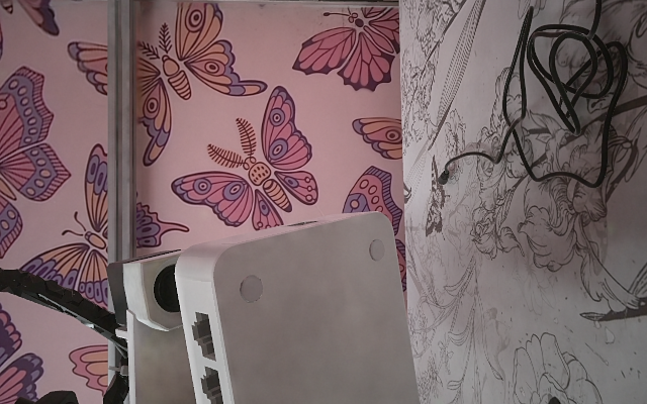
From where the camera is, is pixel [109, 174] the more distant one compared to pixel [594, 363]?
yes
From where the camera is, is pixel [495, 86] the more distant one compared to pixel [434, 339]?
no
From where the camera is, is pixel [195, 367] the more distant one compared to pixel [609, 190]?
no
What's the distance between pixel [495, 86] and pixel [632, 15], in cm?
14.4
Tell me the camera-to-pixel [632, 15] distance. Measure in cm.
22.1
